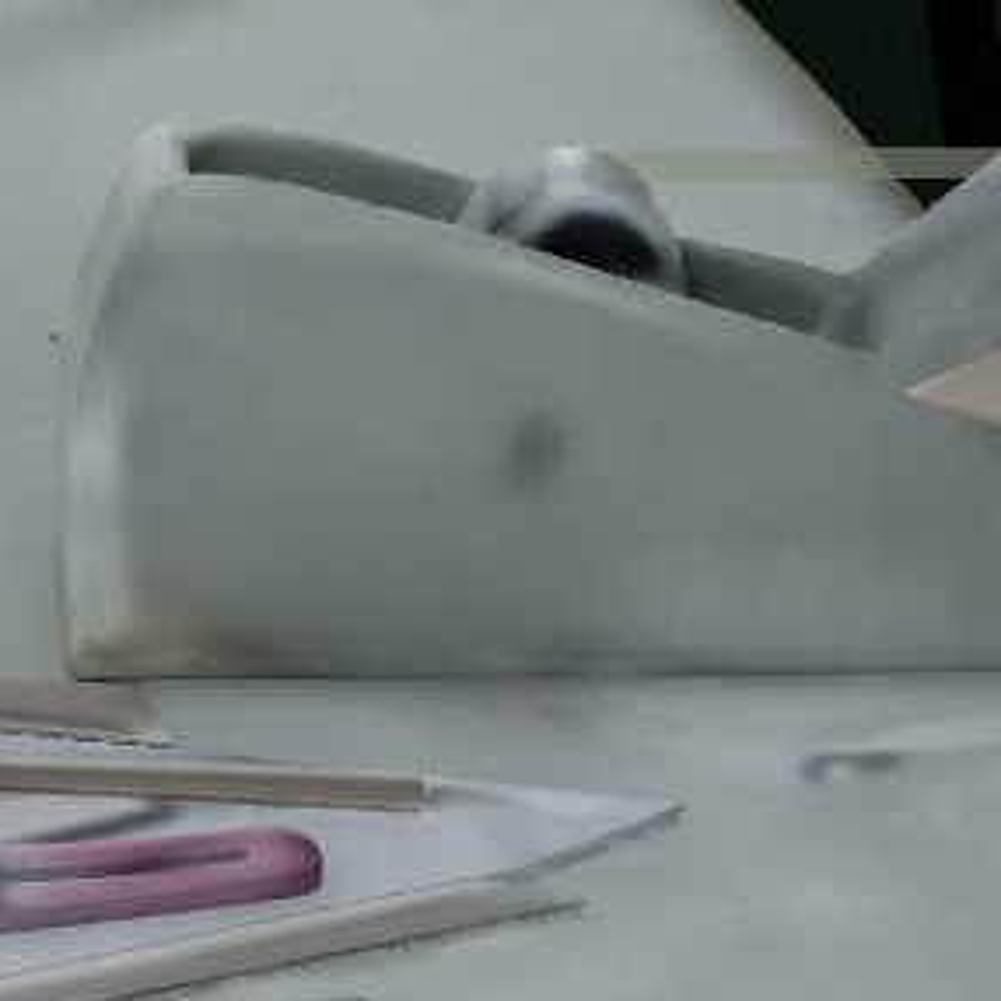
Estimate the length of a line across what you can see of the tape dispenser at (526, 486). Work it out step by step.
Physical size ≈ 10.7 cm
Edges: (526, 154), (526, 678)
Size in pixels = 678 − 154 = 524 px
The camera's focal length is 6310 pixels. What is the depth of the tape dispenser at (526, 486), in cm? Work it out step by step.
Depth = focal length × physical size / size in pixels = 6310 × 10.7 / 524 = 128.8 cm
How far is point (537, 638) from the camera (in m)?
1.290
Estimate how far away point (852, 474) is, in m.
1.286
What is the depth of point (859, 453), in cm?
128.5
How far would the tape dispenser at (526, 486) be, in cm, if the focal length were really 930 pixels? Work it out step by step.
Depth = focal length × physical size / size in pixels = 930 × 10.7 / 524 = 19.0 cm
